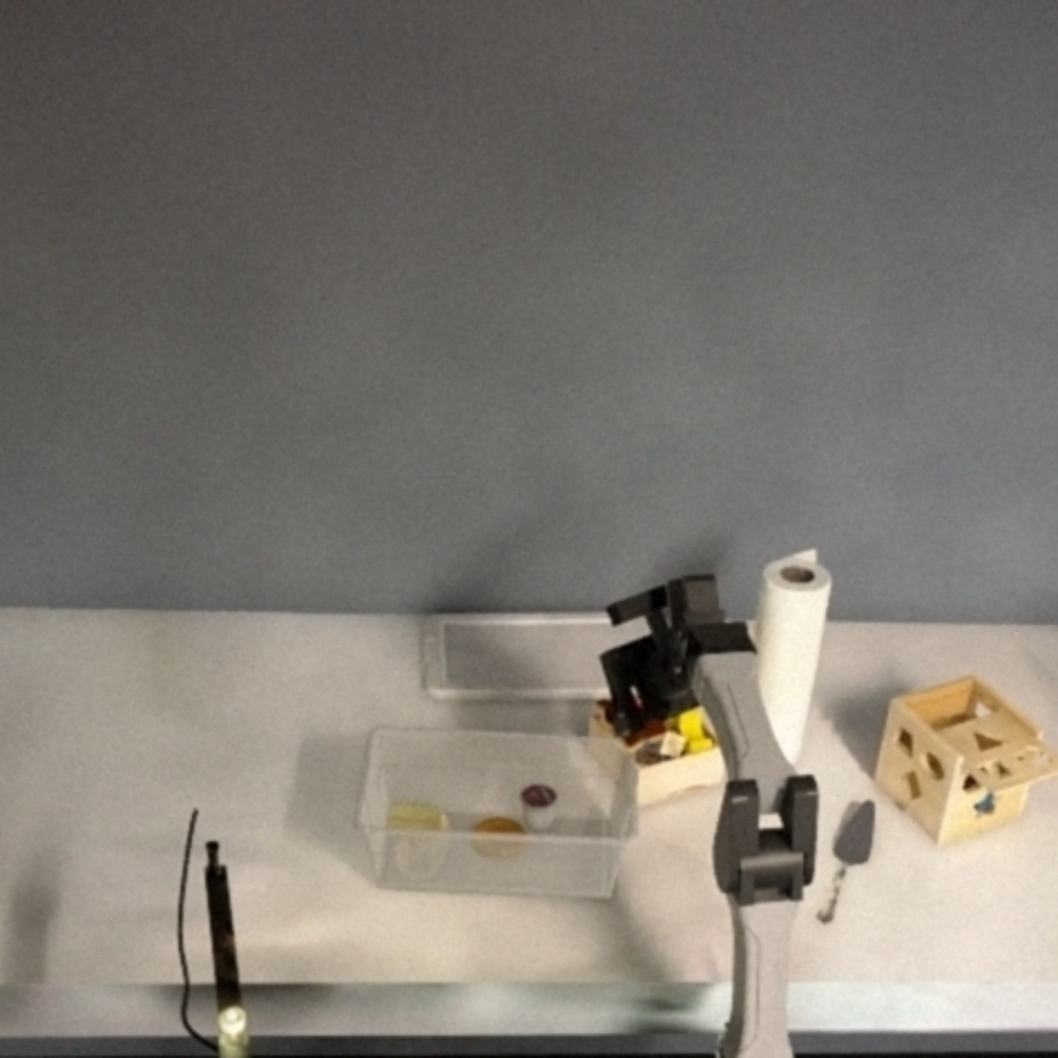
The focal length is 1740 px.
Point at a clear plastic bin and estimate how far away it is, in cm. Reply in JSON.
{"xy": [599, 768], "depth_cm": 220.4}
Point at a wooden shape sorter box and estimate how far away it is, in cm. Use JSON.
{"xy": [943, 809], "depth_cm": 220.6}
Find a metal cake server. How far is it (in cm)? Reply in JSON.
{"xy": [853, 851], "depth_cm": 220.9}
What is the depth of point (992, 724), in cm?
223.6
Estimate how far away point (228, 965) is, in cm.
160.6
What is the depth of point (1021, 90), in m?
2.180
